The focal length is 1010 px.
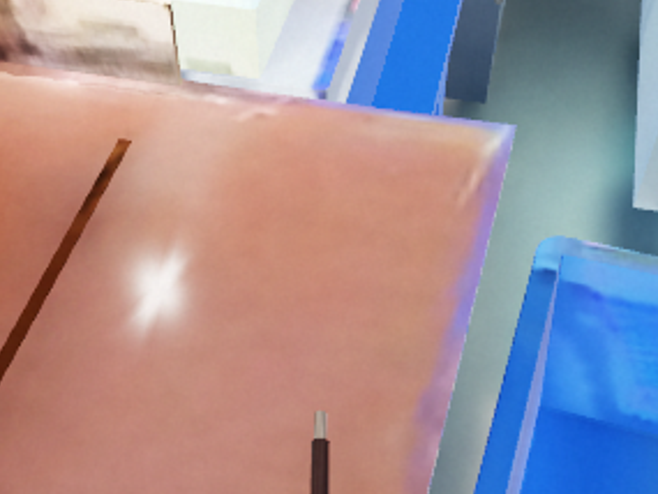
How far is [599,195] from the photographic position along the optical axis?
1433 mm

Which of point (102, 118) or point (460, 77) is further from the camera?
point (460, 77)

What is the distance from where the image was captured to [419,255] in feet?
1.019

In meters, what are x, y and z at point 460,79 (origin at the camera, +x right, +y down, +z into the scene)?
(0.199, -0.253, 1.551)

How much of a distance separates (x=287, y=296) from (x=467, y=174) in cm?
7.9

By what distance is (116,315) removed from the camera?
0.963ft

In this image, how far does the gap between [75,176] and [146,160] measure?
0.95 inches

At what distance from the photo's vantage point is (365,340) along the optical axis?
28.7 centimetres

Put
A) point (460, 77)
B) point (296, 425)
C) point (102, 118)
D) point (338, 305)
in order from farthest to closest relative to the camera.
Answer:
point (460, 77) → point (102, 118) → point (338, 305) → point (296, 425)

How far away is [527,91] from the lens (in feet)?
5.228

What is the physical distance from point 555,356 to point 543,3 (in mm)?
1201

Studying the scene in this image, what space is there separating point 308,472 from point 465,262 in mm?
88

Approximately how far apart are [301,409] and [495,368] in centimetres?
98.0

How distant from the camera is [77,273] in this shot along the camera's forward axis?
30.5 cm

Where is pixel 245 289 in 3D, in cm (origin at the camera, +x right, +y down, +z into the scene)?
(-2.5, 1.3, 30.1)

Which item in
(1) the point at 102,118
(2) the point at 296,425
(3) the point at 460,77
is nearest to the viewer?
(2) the point at 296,425

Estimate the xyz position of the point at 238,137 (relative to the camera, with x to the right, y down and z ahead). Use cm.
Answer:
(-3.1, -3.8, 34.8)

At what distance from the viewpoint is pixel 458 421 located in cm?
116.9

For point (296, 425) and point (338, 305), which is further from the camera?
point (338, 305)

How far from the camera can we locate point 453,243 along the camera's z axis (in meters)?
0.314

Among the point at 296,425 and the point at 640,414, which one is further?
the point at 640,414

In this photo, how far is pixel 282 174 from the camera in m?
0.336

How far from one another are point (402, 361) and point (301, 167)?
0.086 meters
